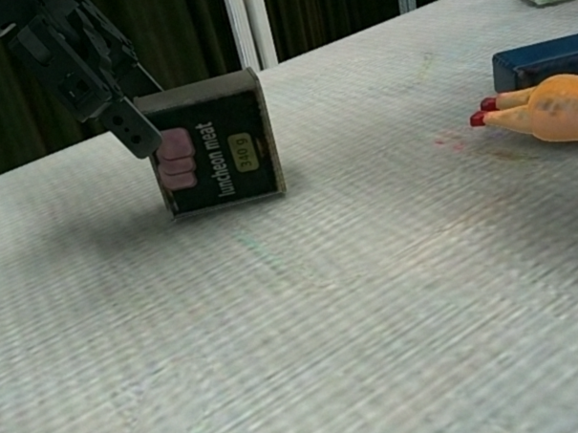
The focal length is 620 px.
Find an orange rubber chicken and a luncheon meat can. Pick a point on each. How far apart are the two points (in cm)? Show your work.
Orange rubber chicken: pixel (576, 116), depth ≈ 40.6 cm
Luncheon meat can: pixel (217, 154), depth ≈ 44.0 cm
Offset across the image ≈ 23.7 cm
Depth offset = 44.0 − 40.6 = 3.4 cm
Total distance = √(offset across the image² + depth offset²) = √(23.7² + 3.4²) = 23.9 cm
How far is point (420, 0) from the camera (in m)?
1.43
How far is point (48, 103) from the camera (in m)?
0.95
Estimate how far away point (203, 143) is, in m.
0.44
